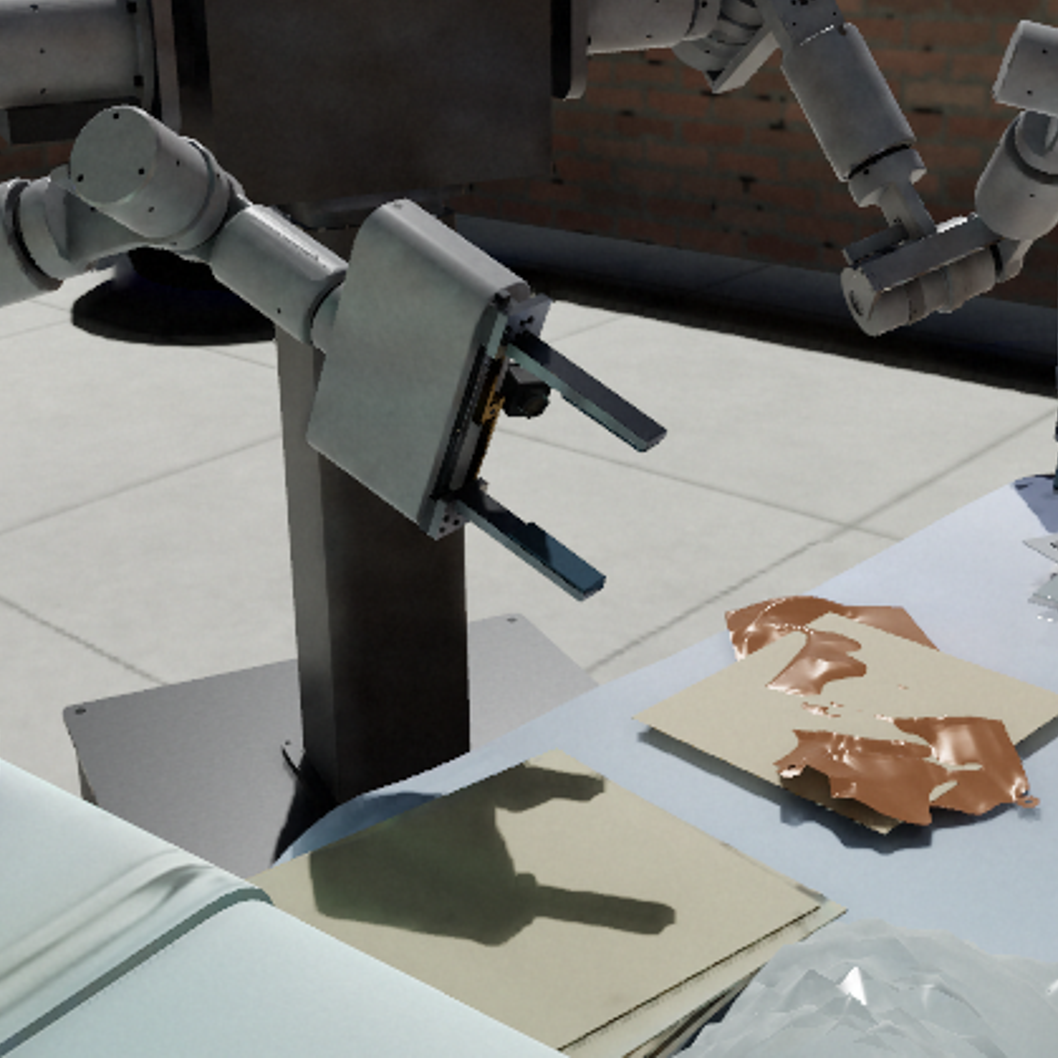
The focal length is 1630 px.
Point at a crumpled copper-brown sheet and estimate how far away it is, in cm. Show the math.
Location: (885, 773)
Edges: (778, 767), (1025, 773)
Span in the image = √((1025 − 778)² + (773 − 767)²) = 247 px
True span ≈ 13.1 cm
Distance from the camera = focal length × true span / span in the image = 1630 × 13.1 / 247 = 86.4 cm
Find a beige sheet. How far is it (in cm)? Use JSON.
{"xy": [733, 718], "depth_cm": 92.2}
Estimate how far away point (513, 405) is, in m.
0.900
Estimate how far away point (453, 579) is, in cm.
155.0
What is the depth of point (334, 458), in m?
0.937
